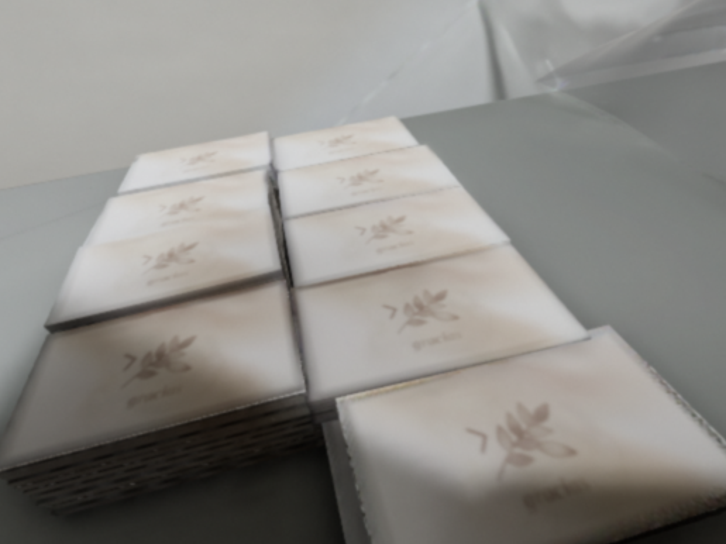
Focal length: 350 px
1. how long the card located at column 234, row 362 in real life
Measure in centimetres. No need to be exact.
Around 9 centimeters.
2. What is the depth value of the card located at column 234, row 362? Measure in centimetres. No need to be exact.
Around 11 centimeters.
